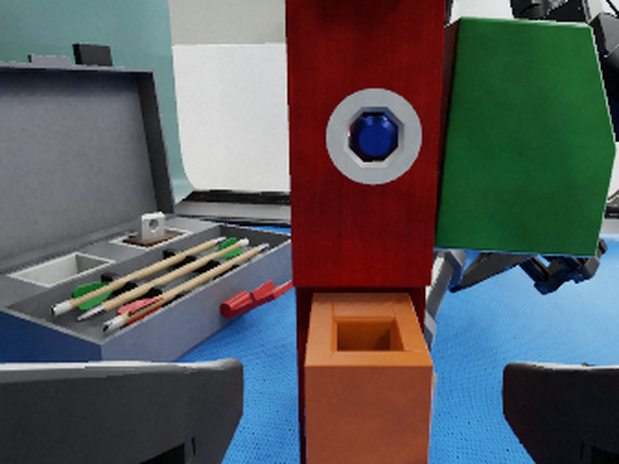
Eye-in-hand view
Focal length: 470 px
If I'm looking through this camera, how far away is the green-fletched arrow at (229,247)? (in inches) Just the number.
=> 18.5
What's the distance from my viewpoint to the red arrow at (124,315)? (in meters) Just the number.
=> 0.337
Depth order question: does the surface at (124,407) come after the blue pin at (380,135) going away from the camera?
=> No
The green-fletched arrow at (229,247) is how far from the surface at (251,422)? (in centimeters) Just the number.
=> 21.1
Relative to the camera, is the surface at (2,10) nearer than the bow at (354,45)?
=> No
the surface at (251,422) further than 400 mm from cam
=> No
